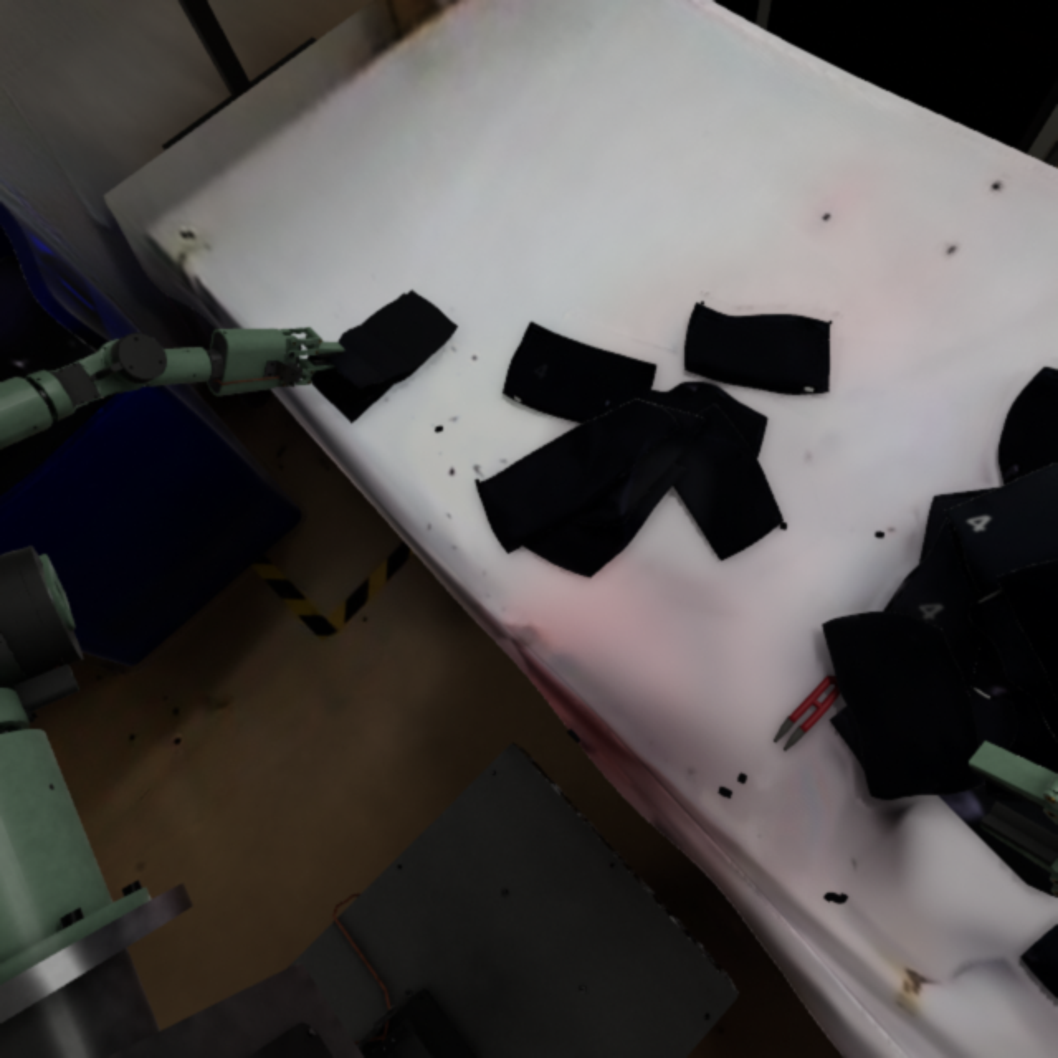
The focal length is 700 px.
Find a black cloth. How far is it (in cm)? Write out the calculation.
Pixel: (875, 667)
Edges: (882, 612), (932, 795)
Size in pixels = √((932 − 882)² + (795 − 612)²) = 190 px
True size ≈ 21.9 cm
Depth = focal length × true size / size in pixels = 700 × 21.9 / 190 = 80.7 cm
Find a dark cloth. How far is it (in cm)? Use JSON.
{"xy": [382, 343], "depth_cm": 118.6}
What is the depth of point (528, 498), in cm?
105.9
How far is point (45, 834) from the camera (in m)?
0.395
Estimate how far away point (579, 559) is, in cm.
101.8
